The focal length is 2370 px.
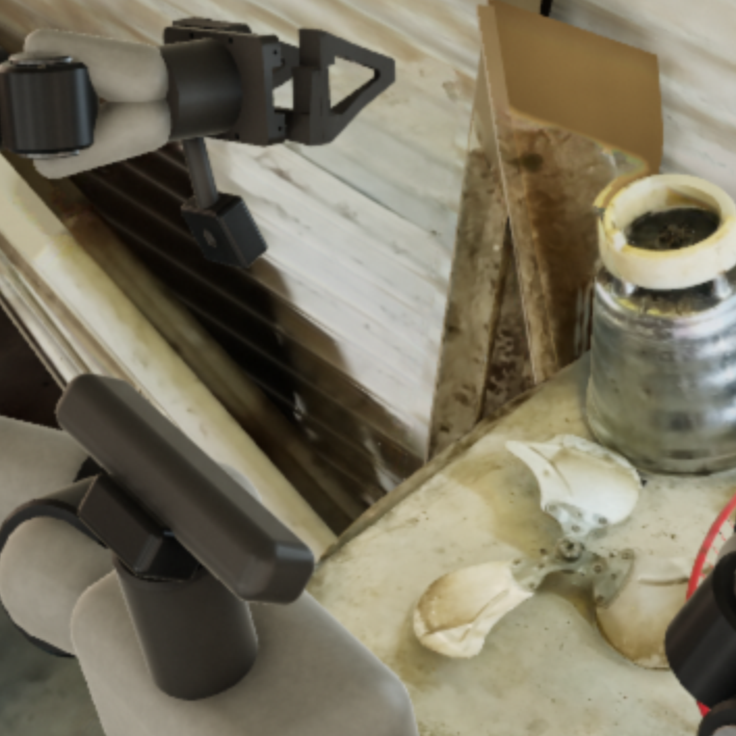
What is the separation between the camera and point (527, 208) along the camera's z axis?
1986 millimetres

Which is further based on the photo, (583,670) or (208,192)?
(583,670)

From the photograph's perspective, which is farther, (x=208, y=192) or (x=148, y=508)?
(x=208, y=192)

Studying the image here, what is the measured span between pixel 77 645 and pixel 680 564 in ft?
1.88

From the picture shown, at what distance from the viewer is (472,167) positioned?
2.14 meters

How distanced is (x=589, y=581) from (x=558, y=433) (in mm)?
157

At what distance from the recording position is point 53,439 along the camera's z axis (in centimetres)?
152.1

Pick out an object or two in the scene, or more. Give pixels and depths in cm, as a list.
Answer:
- grey mixer jar (732, 337): 175.8 cm

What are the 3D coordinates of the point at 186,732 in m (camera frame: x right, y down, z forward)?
(-0.094, 0.189, 1.238)

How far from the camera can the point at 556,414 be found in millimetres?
1907

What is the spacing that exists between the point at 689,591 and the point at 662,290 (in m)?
0.27

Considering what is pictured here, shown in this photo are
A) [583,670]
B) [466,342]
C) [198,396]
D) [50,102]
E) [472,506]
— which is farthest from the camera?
[198,396]

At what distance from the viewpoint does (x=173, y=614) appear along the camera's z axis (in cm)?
119.4

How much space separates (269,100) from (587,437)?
1.951ft

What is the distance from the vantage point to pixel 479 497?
1855mm

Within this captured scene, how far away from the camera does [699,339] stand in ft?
5.76

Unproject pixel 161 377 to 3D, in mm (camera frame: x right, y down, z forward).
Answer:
(-239, 11, 2740)

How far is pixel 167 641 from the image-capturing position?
1210 millimetres
